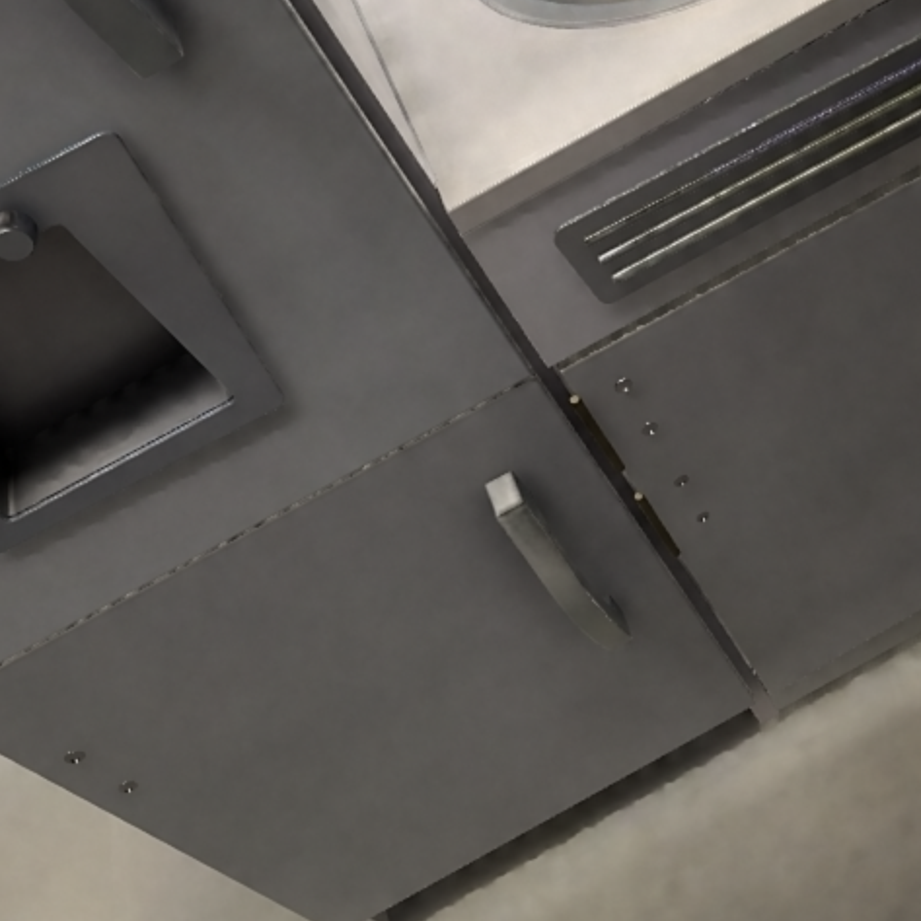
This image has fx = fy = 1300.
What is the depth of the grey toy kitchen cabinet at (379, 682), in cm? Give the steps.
True span ≈ 25.1 cm
Endpoints: (126, 822), (646, 536)
Apparent span = sqrt((646 - 126)^2 + (822 - 536)^2) = 593 px
Distance = focal length * true span / apparent span = 1300 * 25.1 / 593 = 55.0 cm
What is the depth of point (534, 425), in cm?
48.0
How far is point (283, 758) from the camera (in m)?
0.56
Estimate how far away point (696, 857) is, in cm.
69.0
